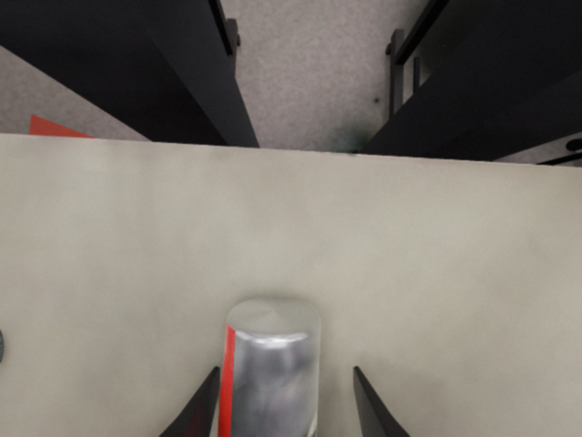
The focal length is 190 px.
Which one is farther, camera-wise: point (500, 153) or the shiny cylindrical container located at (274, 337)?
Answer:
point (500, 153)
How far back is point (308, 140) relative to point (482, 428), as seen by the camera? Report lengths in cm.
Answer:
79.5 centimetres
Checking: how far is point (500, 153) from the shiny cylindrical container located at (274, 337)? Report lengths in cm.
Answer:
47.4 centimetres
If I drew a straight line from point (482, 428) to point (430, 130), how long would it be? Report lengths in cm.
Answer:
38.0 centimetres
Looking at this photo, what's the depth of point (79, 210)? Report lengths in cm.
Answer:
12.8 centimetres
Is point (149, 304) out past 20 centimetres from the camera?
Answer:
no
